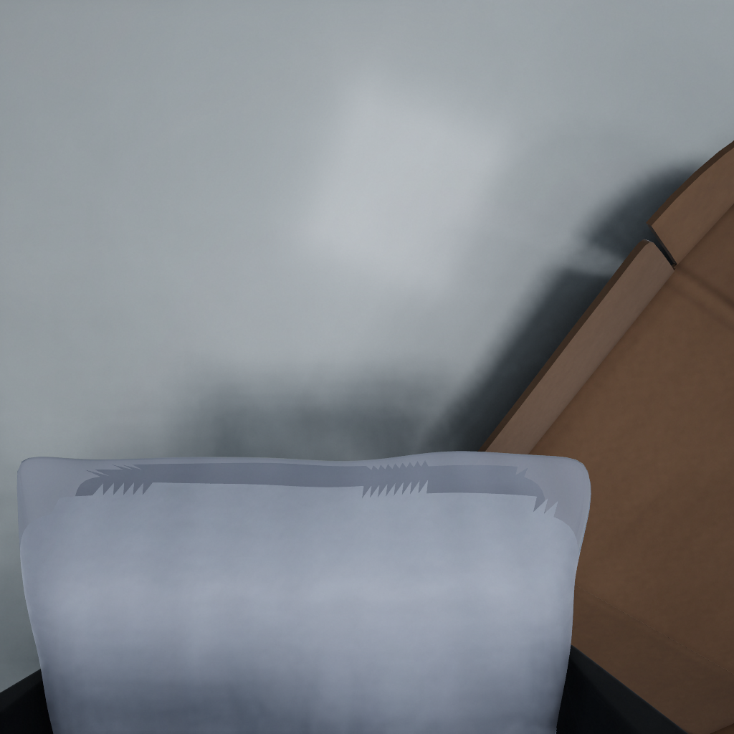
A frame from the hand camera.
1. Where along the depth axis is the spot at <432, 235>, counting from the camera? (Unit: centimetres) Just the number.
14.8
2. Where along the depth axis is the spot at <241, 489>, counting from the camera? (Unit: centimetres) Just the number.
6.5
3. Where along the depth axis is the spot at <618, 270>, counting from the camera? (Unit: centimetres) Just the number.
10.9
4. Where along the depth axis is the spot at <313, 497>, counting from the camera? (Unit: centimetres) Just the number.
6.4
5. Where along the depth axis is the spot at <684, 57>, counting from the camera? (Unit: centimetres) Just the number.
13.6
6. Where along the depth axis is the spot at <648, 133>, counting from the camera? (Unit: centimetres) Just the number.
14.1
